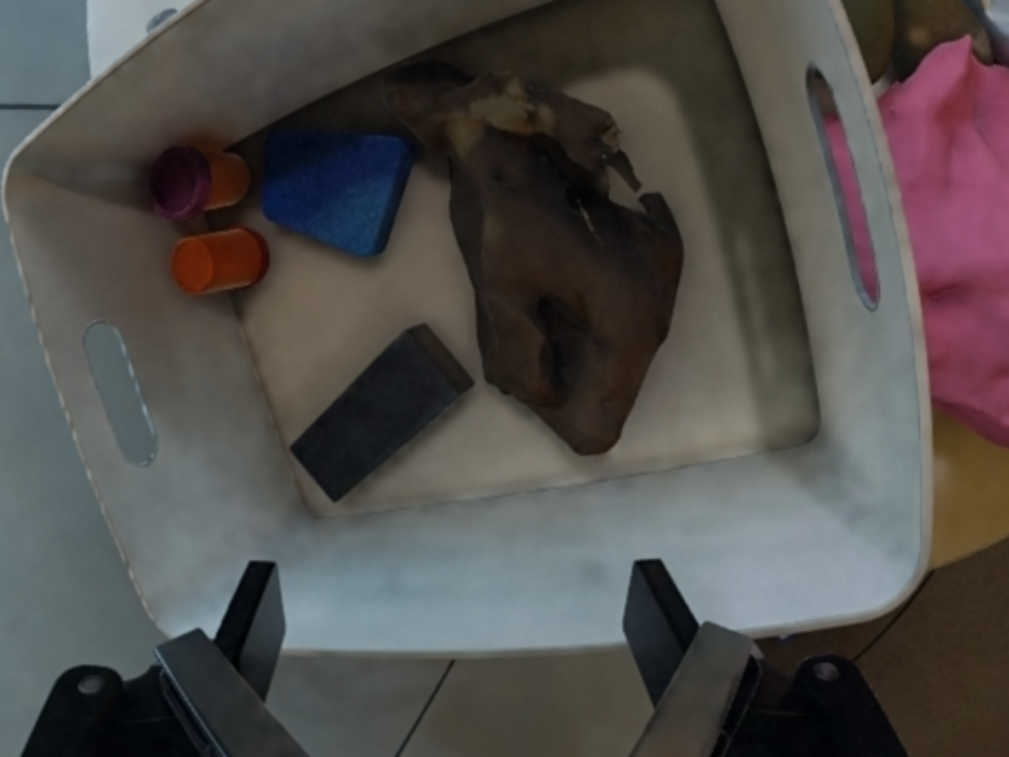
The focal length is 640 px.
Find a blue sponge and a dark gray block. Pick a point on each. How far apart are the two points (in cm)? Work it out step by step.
Blue sponge: at (355, 174), depth ≈ 35.3 cm
Dark gray block: at (360, 430), depth ≈ 39.1 cm
Difference in the image plane ≈ 14.9 cm
Depth difference = 39.1 - 35.3 = 3.8 cm
Total distance = √(difference in the image plane² + depth difference²) = √(14.9² + 3.8²) = 15.4 cm
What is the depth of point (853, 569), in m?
0.203
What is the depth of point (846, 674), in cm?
9.4
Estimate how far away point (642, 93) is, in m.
0.298
